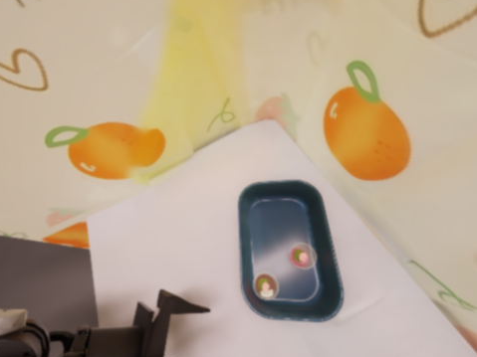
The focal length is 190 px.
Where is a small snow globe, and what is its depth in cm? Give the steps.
Position in the image: (267, 290)
Edges: (256, 294), (274, 277)
Size in pixels = sqrt((274 - 256)^2 + (294 - 277)^2) = 25 px
Actual size ≈ 4.3 cm
Depth = focal length * actual size / size in pixels = 190 * 4.3 / 25 = 32.7 cm
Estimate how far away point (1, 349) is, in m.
0.167
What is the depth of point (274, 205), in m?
0.447
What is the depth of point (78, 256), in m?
1.313
